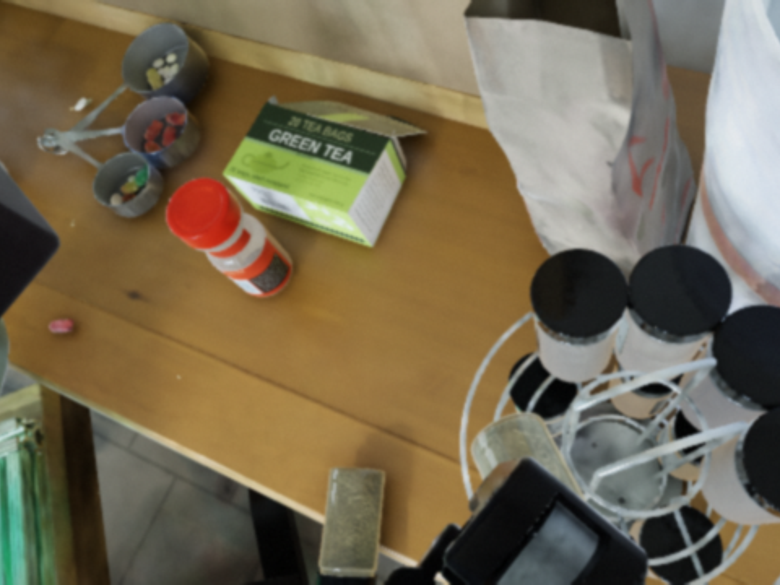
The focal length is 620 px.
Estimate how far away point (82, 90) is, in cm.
72.4
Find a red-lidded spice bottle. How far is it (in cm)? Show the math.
Location: (244, 247)
Endpoints: (230, 277), (272, 235)
Apparent size = √((272 - 230)² + (277 - 235)²) = 59 px
True size ≈ 5.1 cm
Depth = focal length · true size / apparent size = 620 · 5.1 / 59 = 53.6 cm
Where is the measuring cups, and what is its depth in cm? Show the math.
Location: (161, 103)
Endpoints: (97, 169), (206, 58)
Apparent size = √((206 - 97)² + (169 - 58)²) = 156 px
True size ≈ 16.5 cm
Depth = focal length · true size / apparent size = 620 · 16.5 / 156 = 65.6 cm
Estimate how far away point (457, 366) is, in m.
0.531
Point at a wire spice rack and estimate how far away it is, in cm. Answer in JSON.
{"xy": [634, 470], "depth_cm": 47.0}
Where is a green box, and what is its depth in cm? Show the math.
Location: (283, 148)
Endpoints: (245, 136), (401, 187)
Apparent size = √((401 - 245)² + (187 - 136)²) = 164 px
True size ≈ 15.0 cm
Depth = focal length · true size / apparent size = 620 · 15.0 / 164 = 56.7 cm
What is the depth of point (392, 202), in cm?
59.4
